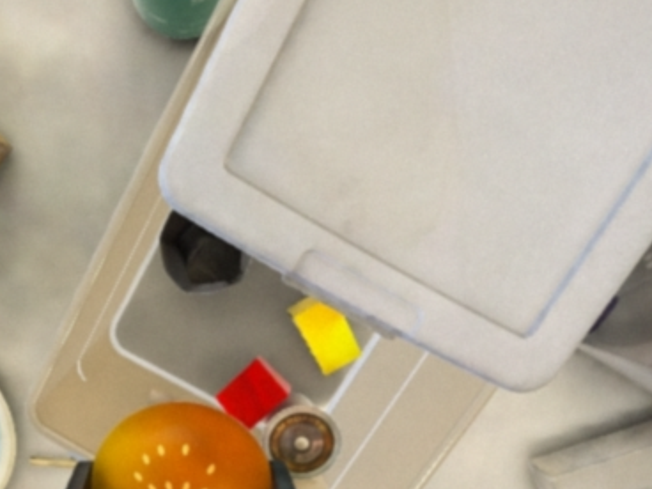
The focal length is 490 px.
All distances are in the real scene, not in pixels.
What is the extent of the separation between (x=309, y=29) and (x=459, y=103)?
69mm

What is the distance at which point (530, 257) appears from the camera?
0.249 m

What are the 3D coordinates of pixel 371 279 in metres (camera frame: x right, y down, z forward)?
(0.015, 0.017, 0.224)

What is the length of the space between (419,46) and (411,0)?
17 mm

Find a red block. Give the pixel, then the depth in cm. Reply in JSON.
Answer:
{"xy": [261, 395], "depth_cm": 31.1}

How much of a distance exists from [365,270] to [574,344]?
4.01 inches

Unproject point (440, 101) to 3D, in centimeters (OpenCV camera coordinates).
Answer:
(4.0, -5.4, 23.2)

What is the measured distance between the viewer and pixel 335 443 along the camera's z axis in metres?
0.313

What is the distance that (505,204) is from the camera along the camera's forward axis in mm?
244

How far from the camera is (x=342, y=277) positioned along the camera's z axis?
8.71 inches

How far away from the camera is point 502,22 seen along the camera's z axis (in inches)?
9.39

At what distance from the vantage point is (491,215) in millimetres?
242

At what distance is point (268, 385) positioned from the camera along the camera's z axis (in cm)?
31.3

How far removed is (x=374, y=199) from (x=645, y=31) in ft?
0.408

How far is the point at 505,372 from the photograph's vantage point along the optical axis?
0.804 ft

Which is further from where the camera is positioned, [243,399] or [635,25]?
[243,399]
